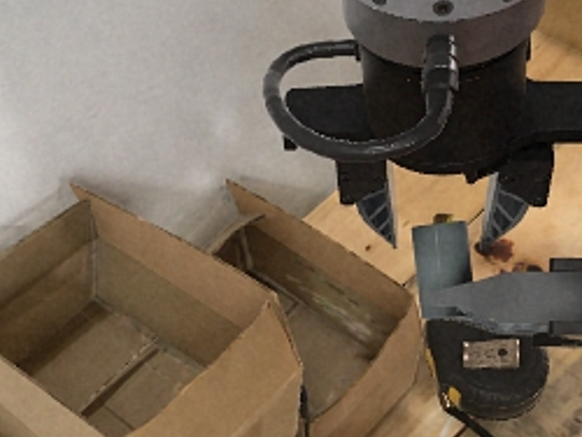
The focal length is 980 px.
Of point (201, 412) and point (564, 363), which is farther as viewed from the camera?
point (564, 363)

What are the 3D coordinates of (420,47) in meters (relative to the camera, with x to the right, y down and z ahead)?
(0.046, -0.062, 0.365)

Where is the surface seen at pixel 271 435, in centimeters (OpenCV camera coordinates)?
(-1.1, 12.2, 54.3)

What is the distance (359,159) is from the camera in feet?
1.09

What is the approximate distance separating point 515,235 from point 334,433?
255mm

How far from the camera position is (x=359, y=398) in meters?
0.64

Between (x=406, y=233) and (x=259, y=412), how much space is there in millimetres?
336

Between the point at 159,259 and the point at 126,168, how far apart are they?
0.306ft

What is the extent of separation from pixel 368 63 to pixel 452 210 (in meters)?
0.44

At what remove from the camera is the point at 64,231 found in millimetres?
574

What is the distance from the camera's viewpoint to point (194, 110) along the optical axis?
2.148ft

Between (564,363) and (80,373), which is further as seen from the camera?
(564,363)

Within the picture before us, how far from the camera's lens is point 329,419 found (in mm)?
609

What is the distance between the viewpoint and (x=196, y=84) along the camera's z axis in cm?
64.3

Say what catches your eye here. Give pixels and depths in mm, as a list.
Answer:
- grey coupler (450, 259): 504 mm
- empty cardboard box (80, 352): 617 mm

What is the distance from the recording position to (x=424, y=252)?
20.00 inches

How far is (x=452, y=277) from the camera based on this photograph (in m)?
0.50
